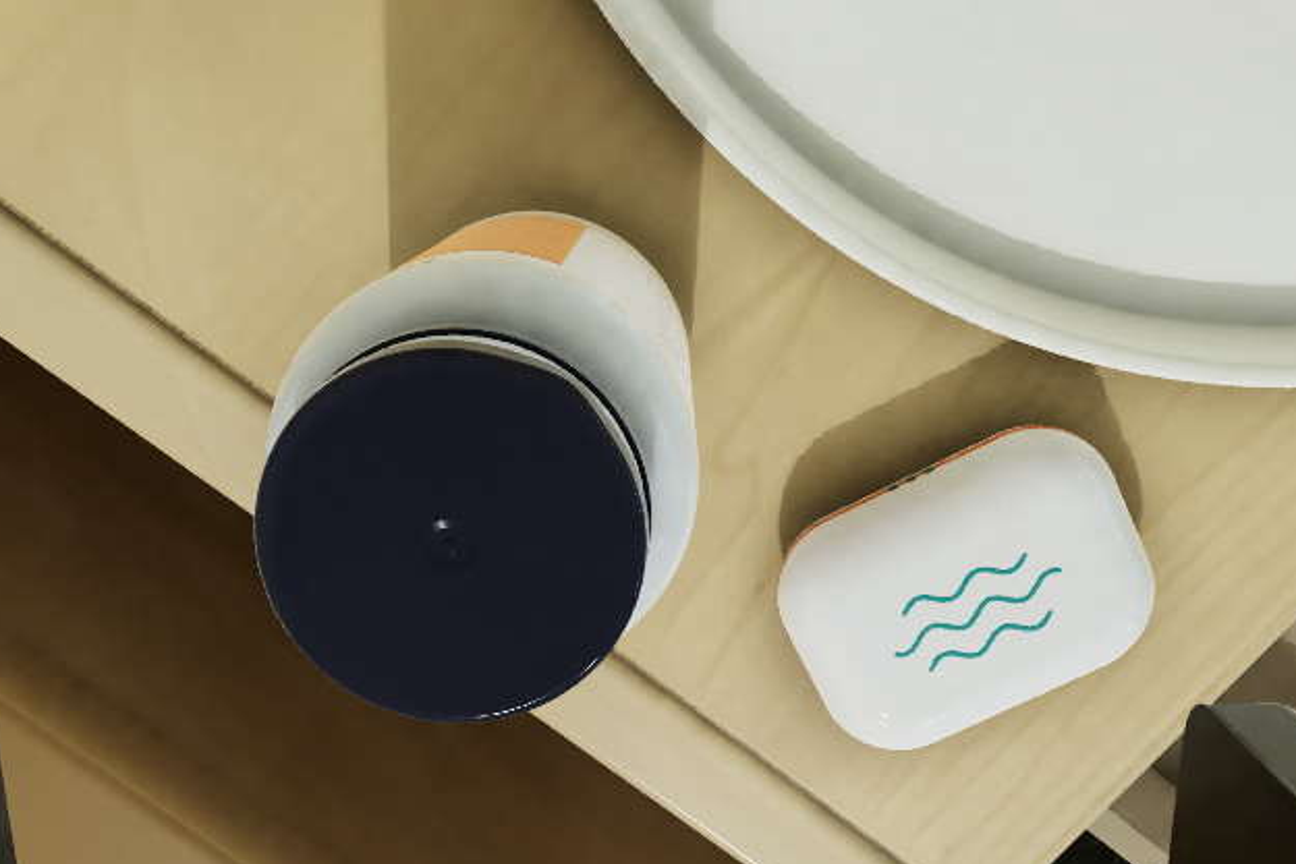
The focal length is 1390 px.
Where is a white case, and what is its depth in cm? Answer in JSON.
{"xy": [948, 550], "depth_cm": 22.5}
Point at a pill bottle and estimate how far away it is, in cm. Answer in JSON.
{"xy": [477, 516], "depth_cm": 13.6}
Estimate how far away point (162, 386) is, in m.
0.236
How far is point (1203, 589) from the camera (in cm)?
25.0
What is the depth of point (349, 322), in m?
0.150
